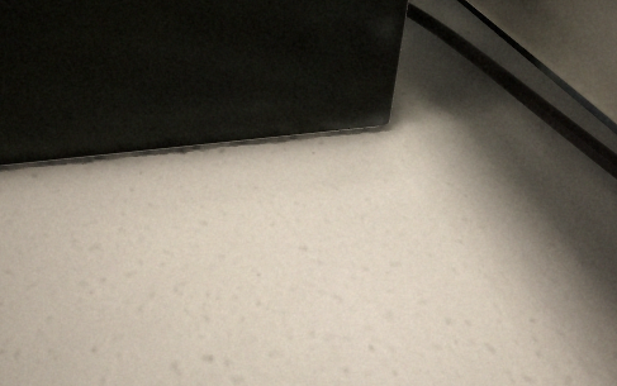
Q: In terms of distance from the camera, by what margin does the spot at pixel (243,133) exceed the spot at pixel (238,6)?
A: 27 mm
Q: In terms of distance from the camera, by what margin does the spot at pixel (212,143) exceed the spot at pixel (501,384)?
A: 63 mm
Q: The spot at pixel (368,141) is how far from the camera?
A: 208 mm
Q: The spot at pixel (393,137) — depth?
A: 211 mm
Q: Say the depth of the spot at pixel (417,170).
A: 197 mm
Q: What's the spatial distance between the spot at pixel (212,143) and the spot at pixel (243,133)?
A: 11 mm
